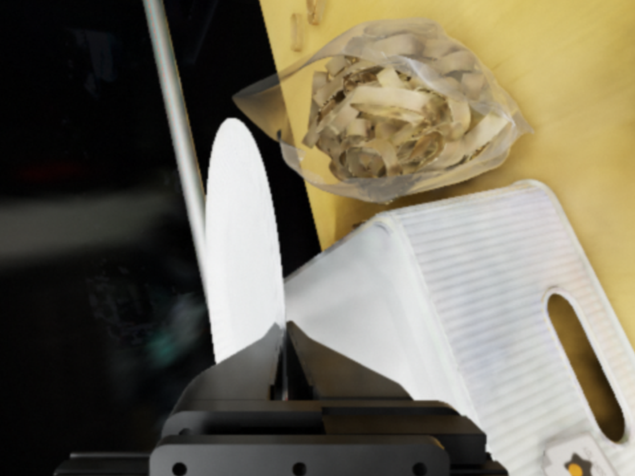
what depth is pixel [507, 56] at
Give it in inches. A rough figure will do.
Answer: 14
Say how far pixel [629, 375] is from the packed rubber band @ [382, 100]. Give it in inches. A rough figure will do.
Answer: 10
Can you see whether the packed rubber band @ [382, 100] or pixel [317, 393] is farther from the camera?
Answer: packed rubber band @ [382, 100]
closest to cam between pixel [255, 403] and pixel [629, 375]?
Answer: pixel [255, 403]
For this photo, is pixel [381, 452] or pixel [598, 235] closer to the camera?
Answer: pixel [381, 452]
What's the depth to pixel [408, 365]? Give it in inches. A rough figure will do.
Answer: 11
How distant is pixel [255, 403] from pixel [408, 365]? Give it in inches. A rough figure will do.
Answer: 8
